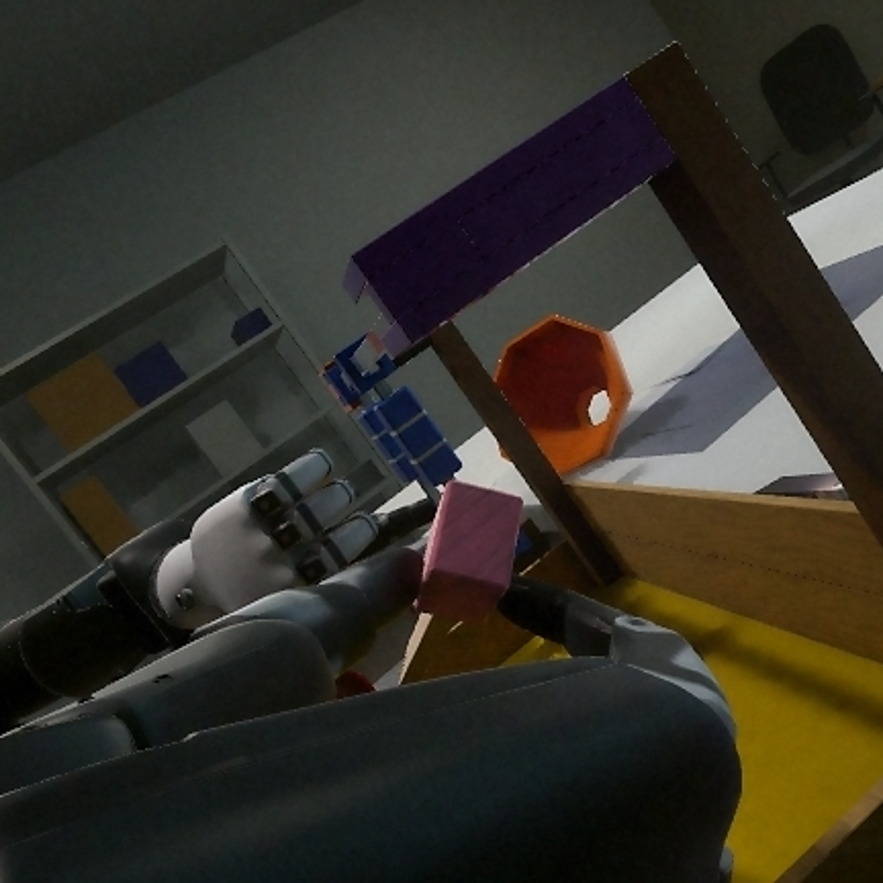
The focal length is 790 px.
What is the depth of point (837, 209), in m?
0.898
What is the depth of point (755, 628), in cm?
35.0
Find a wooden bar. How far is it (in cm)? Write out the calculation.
Location: (454, 573)
Opposite edges: (421, 581), (500, 599)
Size in the image = √((500 - 421)² + (599 - 581)²) = 81 px
True size ≈ 1.7 cm
Distance from the camera = focal length × true size / size in the image = 790 × 1.7 / 81 = 16.6 cm
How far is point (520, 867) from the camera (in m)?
0.069
